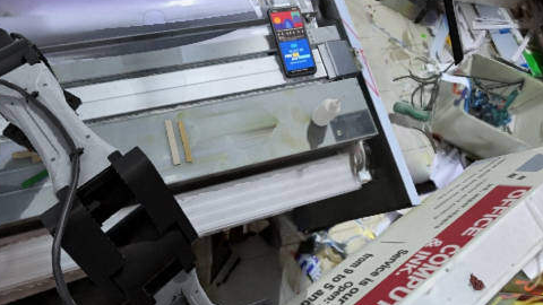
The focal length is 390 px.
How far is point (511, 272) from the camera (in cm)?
122.1
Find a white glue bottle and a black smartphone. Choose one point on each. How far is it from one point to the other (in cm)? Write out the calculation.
White glue bottle: pixel (333, 107), depth: about 75.6 cm
Black smartphone: pixel (294, 57), depth: about 85.1 cm
Gap across the image: about 12.6 cm
Depth gap = 85.1 - 75.6 = 9.5 cm
Total distance = sqrt(gap across the image^2 + depth gap^2) = sqrt(12.6^2 + 9.5^2) = 15.8 cm
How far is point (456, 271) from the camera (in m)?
1.190
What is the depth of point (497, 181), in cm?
160.1
